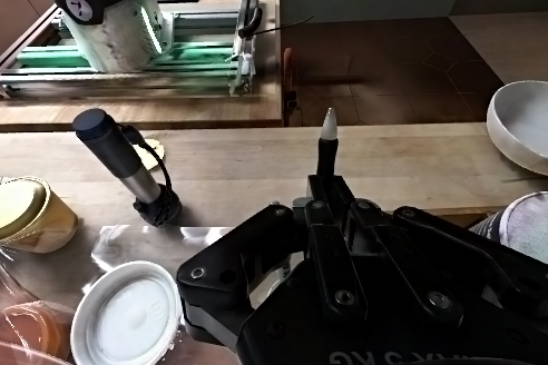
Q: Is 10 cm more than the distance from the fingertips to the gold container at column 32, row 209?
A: nope
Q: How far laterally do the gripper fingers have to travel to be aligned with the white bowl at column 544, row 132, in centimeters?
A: Maybe 33.2 cm right.
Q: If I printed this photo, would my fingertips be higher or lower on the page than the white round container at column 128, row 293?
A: The fingertips are higher in the photo.
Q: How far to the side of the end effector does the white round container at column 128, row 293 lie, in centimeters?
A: Approximately 17.6 cm left.
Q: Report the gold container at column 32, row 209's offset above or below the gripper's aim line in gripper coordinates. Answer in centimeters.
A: It's 5.2 cm down in the gripper's frame.
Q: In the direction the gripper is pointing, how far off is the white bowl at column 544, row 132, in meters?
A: Still 0.198 m.
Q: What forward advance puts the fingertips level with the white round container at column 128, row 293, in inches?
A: 1.3 in in the pointing direction.
